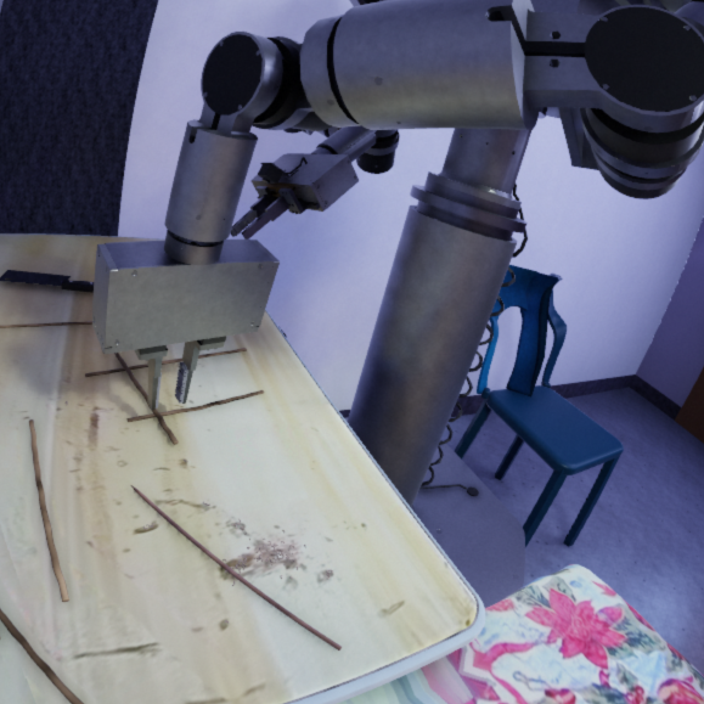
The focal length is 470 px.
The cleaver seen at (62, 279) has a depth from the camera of 26.4 inches.
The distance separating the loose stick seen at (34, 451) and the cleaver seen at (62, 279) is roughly 16.9 inches.
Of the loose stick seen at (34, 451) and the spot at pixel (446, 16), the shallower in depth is the spot at pixel (446, 16).
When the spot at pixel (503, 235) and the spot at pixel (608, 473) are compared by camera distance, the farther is the spot at pixel (608, 473).
